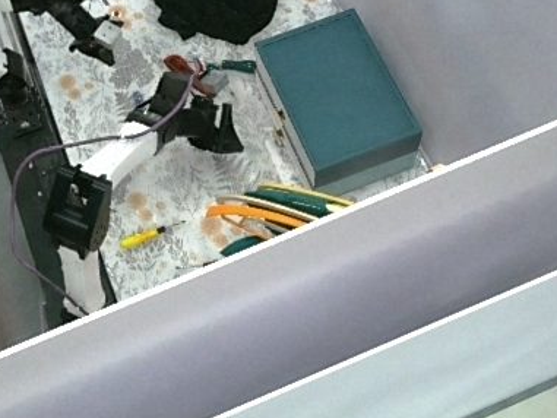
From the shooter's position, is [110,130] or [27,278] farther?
[110,130]

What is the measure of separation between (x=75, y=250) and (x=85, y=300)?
0.137 metres

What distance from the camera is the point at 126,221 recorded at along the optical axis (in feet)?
5.923

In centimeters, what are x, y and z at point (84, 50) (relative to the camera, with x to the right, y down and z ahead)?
(-40.1, -32.7, 171.5)

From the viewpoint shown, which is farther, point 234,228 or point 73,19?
point 234,228

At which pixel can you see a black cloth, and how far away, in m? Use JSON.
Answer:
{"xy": [237, 3], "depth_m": 1.984}

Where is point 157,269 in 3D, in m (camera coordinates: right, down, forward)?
(-0.252, 0.125, 1.761)

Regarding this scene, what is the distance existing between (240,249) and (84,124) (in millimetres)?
488

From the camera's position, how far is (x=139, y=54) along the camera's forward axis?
1.974 metres

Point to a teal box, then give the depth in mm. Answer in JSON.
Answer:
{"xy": [332, 69], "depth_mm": 1756}

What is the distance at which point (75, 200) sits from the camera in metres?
1.839

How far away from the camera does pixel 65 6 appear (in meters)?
1.628

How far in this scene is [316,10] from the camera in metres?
2.012

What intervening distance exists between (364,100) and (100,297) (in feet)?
2.146

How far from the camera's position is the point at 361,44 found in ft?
5.835

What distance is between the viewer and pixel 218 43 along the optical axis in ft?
6.502

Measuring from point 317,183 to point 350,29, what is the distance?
0.346m

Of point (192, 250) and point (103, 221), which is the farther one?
point (192, 250)

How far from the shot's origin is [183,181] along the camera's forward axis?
6.035 feet

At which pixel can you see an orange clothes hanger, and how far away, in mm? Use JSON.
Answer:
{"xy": [236, 208], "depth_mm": 1293}
